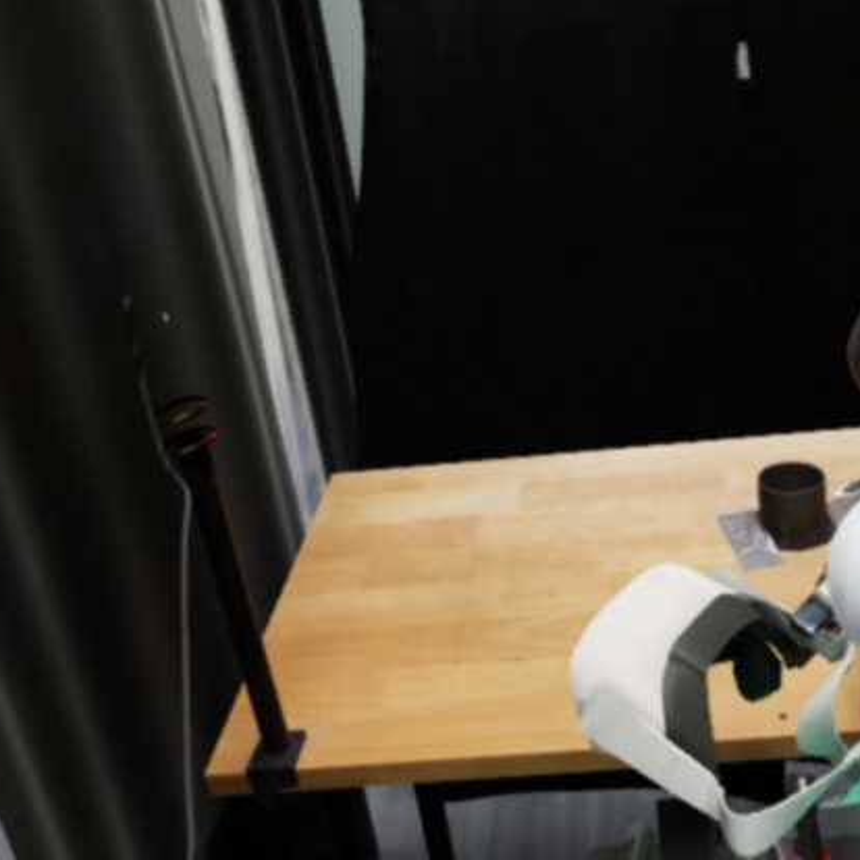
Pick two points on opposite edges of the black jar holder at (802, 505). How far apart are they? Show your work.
True span ≈ 13.1 cm
Opposite edges: (727, 539), (826, 490)
Apparent span = √((826 - 727)² + (539 - 490)²) = 110 px
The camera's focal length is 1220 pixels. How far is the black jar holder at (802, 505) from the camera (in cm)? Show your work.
Distance from the camera = focal length · true span / apparent span = 1220 · 13.1 / 110 = 145.3 cm
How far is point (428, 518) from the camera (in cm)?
157.5
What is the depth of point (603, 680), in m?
0.86
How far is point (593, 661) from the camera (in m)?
0.87
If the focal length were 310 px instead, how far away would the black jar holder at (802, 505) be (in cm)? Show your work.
Distance from the camera = focal length · true span / apparent span = 310 · 13.1 / 110 = 36.9 cm
